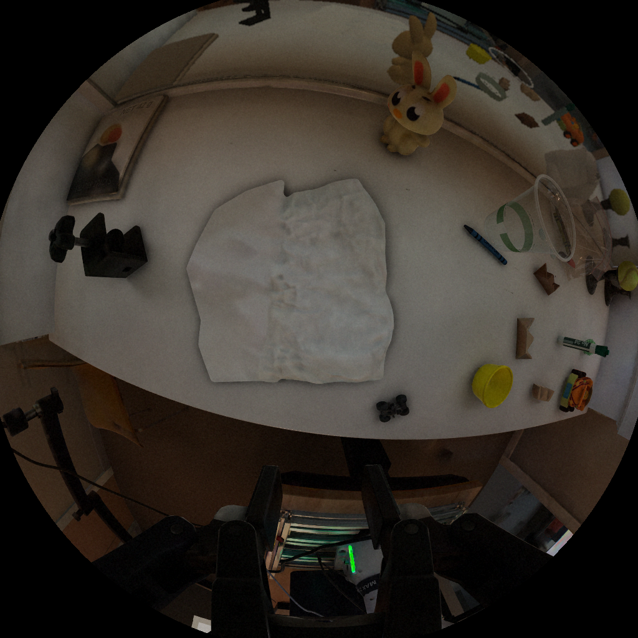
the yellow bunny toy seen at (405, 133) forward distance from tips along the gripper's axis (meters): 0.095
measured fingertip distance to pixel (176, 185) (meters): 0.320
distance, fingertips to the plastic cup seen at (549, 230) (meters): 0.348
pixel (126, 280) offset from the fingertips along pointing direction (meters): 0.131
left or right from the fingertips to the black clamp seen at (121, 255): left
claw alignment to the yellow bunny toy seen at (405, 133) (meters; positive means right and down): [+0.093, -0.280]
fingertip advance needed to reach the white wrinkled sheet seen at (310, 261) (meters): 0.136
pixel (126, 280) horizontal side vs hand: left
